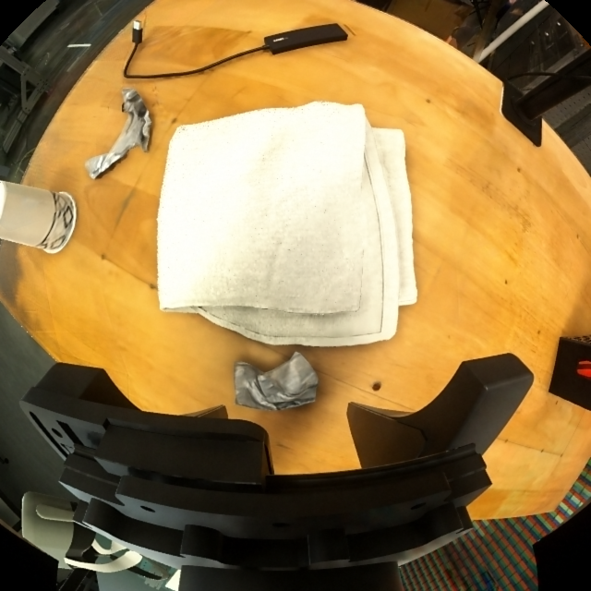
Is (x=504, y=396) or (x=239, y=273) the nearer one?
(x=504, y=396)

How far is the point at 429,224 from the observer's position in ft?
0.71

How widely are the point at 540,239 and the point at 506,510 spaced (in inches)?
17.32

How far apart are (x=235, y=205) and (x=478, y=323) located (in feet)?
0.83

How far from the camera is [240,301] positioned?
0.20 meters

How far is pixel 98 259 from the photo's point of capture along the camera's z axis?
0.21 meters

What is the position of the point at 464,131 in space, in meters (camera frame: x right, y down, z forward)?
(0.187, -0.181, 0.213)

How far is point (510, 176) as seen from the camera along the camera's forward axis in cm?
21.6

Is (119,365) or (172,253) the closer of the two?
(172,253)

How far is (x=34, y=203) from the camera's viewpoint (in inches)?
6.00

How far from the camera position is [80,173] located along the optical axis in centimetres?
20.8

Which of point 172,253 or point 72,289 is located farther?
point 72,289

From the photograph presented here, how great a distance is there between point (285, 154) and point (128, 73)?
0.26 metres

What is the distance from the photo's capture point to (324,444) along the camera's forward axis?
22.7 cm

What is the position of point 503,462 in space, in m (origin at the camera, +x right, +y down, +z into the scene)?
(0.286, 0.229, 0.235)

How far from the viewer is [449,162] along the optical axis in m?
0.21

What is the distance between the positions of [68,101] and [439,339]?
1.797ft
